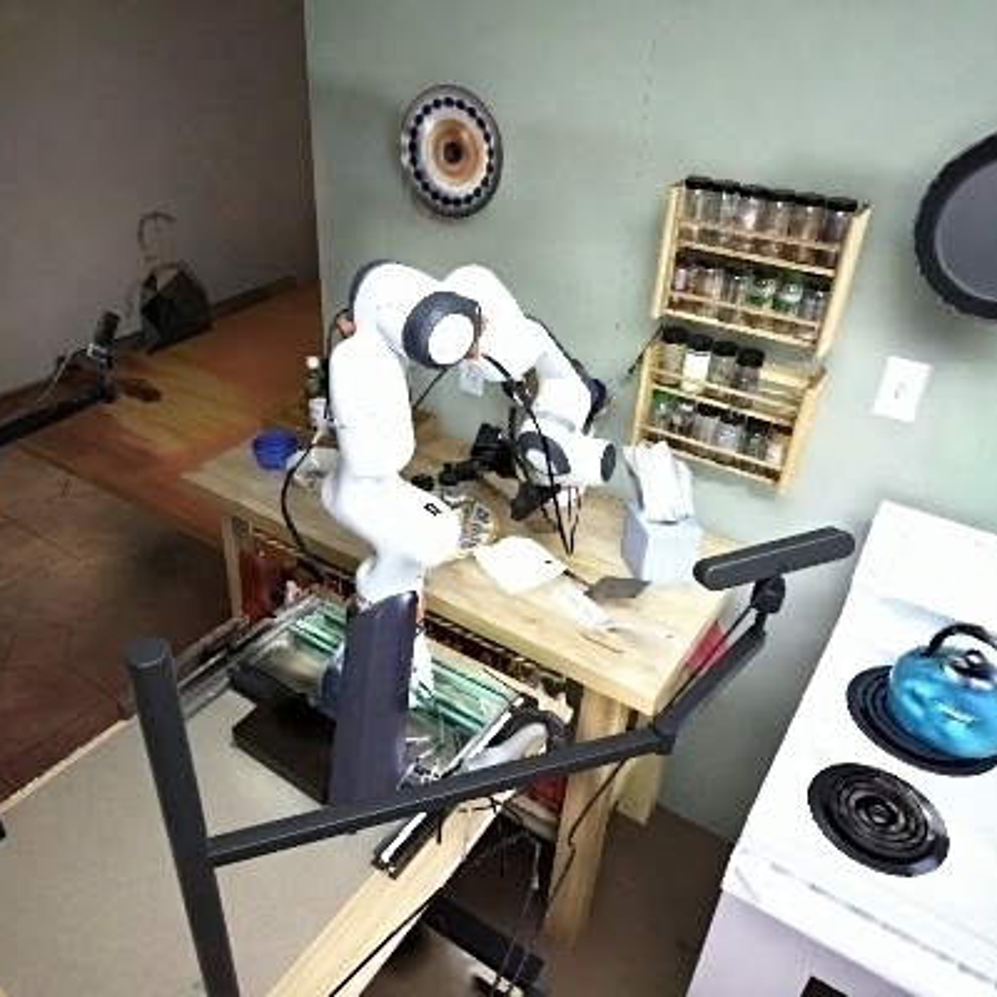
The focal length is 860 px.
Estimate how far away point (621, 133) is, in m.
1.607
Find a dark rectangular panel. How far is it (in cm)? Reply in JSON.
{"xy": [382, 751], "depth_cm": 124.6}
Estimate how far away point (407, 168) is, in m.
1.873
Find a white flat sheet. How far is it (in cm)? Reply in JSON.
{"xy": [519, 572], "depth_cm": 173.3}
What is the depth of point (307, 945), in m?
1.126
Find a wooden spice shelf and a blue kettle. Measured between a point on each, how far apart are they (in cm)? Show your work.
Wooden spice shelf: at (846, 277), depth ≈ 144.5 cm
Blue kettle: at (988, 734), depth ≈ 131.0 cm
Offset across the image ≈ 74.9 cm
Depth offset = 144.5 - 131.0 = 13.5 cm
Distance = √(offset across the image² + depth offset²) = √(74.9² + 13.5²) = 76.1 cm
